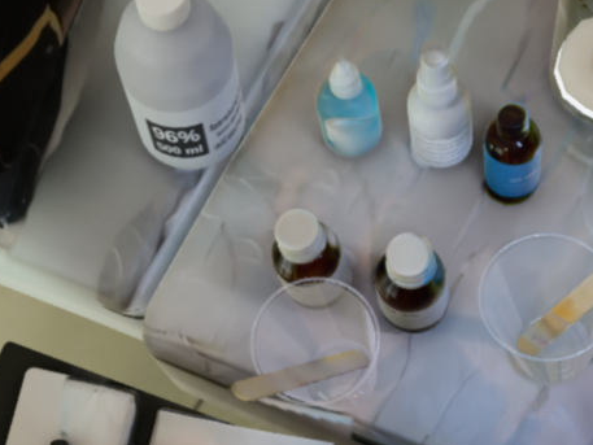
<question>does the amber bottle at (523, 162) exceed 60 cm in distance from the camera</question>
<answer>Yes.</answer>
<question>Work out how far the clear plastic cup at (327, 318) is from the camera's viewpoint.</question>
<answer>84.2 cm.</answer>
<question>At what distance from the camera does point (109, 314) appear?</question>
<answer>99.8 cm.</answer>
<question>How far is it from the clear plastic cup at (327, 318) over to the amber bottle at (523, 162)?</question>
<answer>15.0 cm.</answer>
